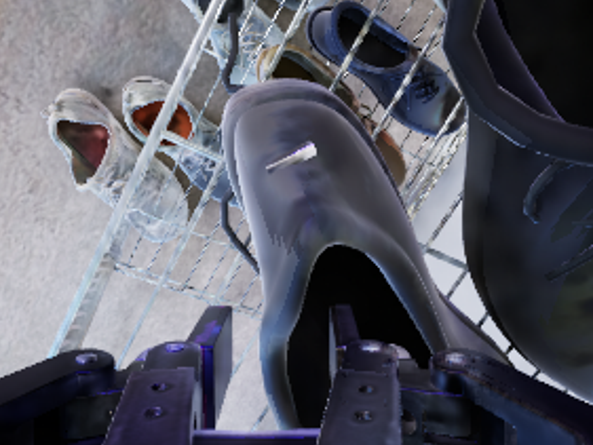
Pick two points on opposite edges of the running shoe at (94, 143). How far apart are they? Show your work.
Real span ≈ 9.7 cm
Endpoints: (69, 166), (118, 123)
Apparent span = √((118 − 69)² + (166 − 123)²) = 65 px
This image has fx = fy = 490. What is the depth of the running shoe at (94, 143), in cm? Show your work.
Distance from the camera = focal length × real span / apparent span = 490 × 9.7 / 65 = 73.1 cm
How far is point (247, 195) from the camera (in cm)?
16.7
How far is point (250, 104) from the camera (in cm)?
19.9
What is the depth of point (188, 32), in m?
0.755
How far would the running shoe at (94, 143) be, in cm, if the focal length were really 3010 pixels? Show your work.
Distance from the camera = focal length × real span / apparent span = 3010 × 9.7 / 65 = 449.2 cm
